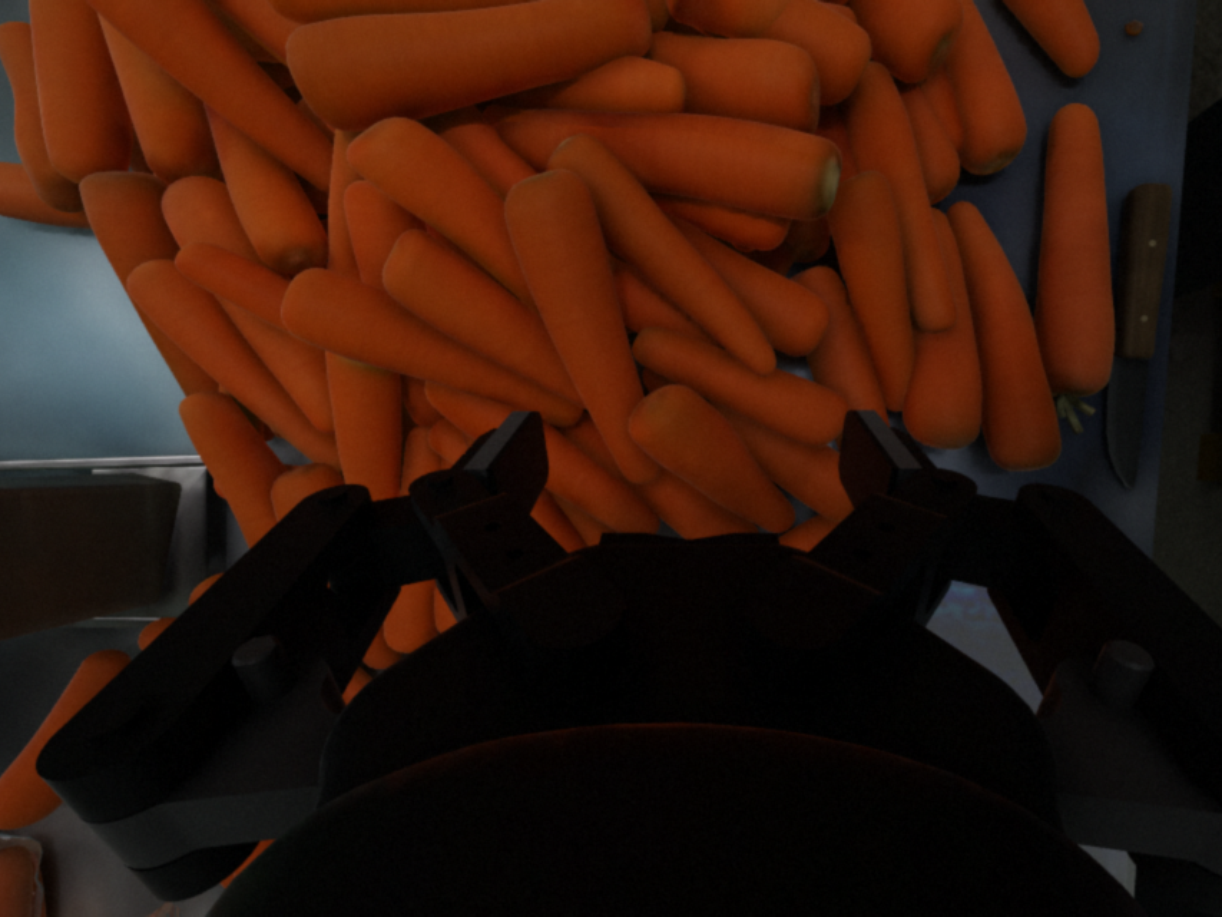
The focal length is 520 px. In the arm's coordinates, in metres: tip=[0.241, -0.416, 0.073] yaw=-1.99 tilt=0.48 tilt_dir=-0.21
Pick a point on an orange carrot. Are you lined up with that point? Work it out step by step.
Orange carrot: at (717, 143)
Going straight down, the gripper lands at: (722, 445)
Gap right in the picture ≈ -0.002 m
Gap up in the picture ≈ 0.157 m
Picture right, in the arm's axes = (cos(yaw), sin(yaw)) = (cos(-1.99), sin(-1.99)) = (-0.407, -0.913)
Picture up, in the arm's axes = (-sin(yaw), cos(yaw)) = (0.913, -0.407)
Move = gap right · picture right + gap up · picture up = -0.002 · (-0.407, -0.913) + 0.157 · (0.913, -0.407) = (0.144, -0.062) m
Target = tip + move = (0.241, -0.416) + (0.144, -0.062) = (0.385, -0.478) m
Length of the move = √(0.144² + (-0.062)²) = 0.157 m
Lined up (within 0.02 m)? 0.157 ≥ 0.02, so no
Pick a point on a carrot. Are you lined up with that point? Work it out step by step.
Carrot: at (360, 328)
Going straight down, the gripper lands at: (722, 445)
Gap right in the picture ≈ -0.196 m
Gap up in the picture ≈ 0.062 m
Picture right, in the arm's axes = (cos(yaw), sin(yaw)) = (cos(-1.99), sin(-1.99)) = (-0.407, -0.913)
Picture up, in the arm's axes = (-sin(yaw), cos(yaw)) = (0.913, -0.407)
Move = gap right · picture right + gap up · picture up = -0.196 · (-0.407, -0.913) + 0.062 · (0.913, -0.407) = (0.136, 0.154) m
Target = tip + move = (0.241, -0.416) + (0.136, 0.154) = (0.377, -0.262) m
Length of the move = √(0.136² + 0.154²) = 0.205 m
Lined up (within 0.02 m)? 0.205 ≥ 0.02, so no
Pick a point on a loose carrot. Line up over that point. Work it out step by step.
Loose carrot: at (1076, 350)
Going straight down, the gripper lands at: (722, 445)
Gap right in the picture ≈ 0.218 m
Gap up in the picture ≈ 0.060 m
Picture right, in the arm's axes = (cos(yaw), sin(yaw)) = (cos(-1.99), sin(-1.99)) = (-0.407, -0.913)
Picture up, in the arm's axes = (-sin(yaw), cos(yaw)) = (0.913, -0.407)
Move = gap right · picture right + gap up · picture up = 0.218 · (-0.407, -0.913) + 0.060 · (0.913, -0.407) = (-0.034, -0.223) m
Target = tip + move = (0.241, -0.416) + (-0.034, -0.223) = (0.207, -0.639) m
Length of the move = √((-0.034)² + (-0.223)²) = 0.226 m
Lined up before the move (within 0.02 m)? 0.226 ≥ 0.02, so no
